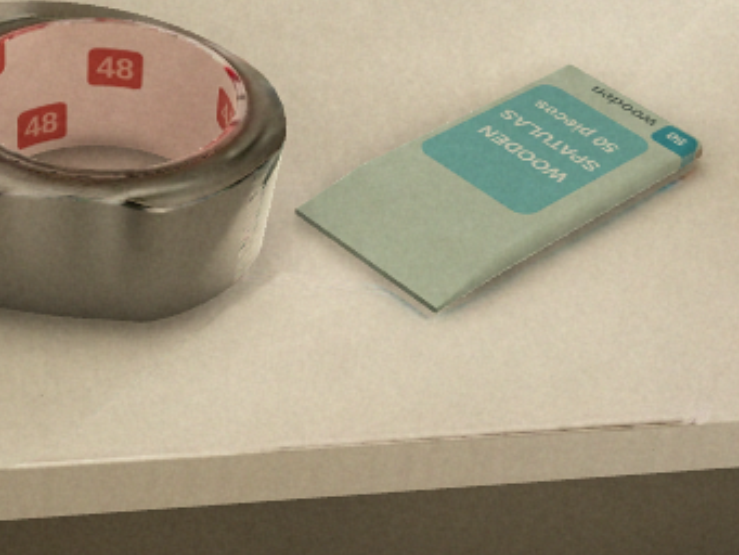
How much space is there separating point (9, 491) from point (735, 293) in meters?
0.216

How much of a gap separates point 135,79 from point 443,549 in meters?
0.167

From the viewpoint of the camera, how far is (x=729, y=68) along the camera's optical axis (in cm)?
62.8

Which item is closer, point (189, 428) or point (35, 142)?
point (189, 428)

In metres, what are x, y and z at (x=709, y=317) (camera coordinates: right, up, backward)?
(0.098, -0.012, -0.517)

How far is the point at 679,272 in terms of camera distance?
0.533 m

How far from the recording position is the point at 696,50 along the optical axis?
63.5 centimetres

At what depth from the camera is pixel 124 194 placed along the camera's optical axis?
0.463 metres

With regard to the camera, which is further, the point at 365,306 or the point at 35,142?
the point at 35,142

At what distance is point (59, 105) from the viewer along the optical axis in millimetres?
537

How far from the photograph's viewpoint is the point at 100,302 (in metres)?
0.483

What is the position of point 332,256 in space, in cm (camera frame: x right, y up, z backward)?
(-1.1, 0.6, -52.1)

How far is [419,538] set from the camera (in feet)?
1.767

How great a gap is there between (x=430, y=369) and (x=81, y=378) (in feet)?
0.301

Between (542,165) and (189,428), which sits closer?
(189,428)

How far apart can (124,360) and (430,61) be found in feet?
0.601

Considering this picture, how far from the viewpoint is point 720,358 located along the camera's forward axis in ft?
1.651
